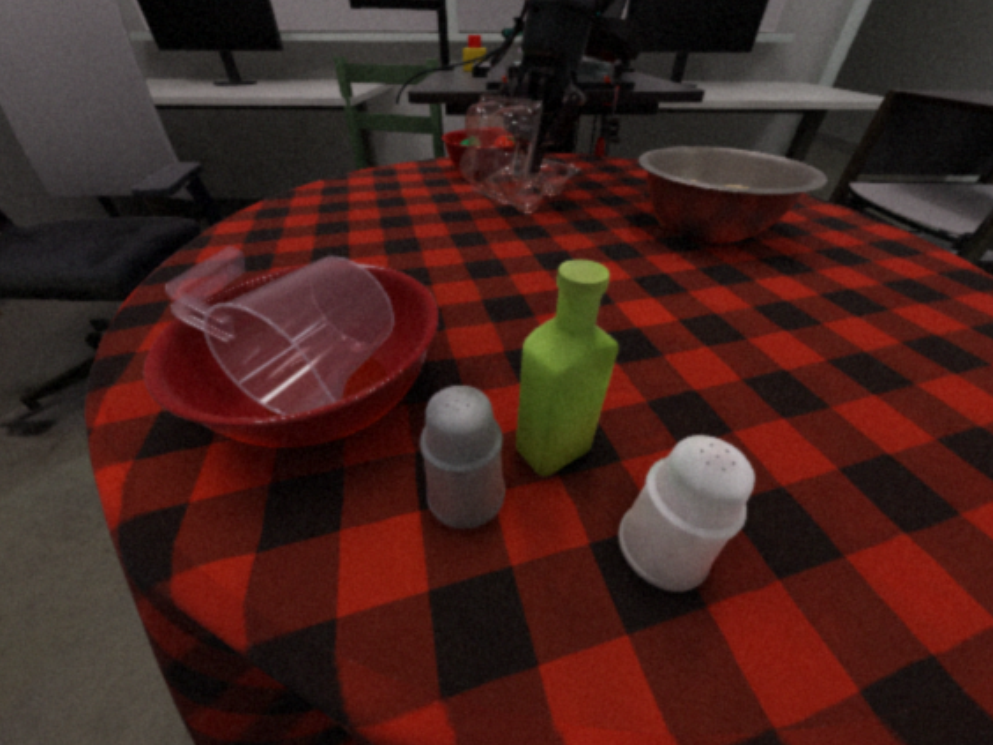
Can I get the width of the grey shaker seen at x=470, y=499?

Just about 3.4cm.

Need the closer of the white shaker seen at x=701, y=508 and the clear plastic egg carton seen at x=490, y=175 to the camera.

The white shaker is closest.

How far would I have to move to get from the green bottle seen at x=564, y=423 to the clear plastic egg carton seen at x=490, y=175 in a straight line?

Close to 36.9cm.

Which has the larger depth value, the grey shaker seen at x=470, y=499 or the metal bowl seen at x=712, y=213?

I'd go with the metal bowl.

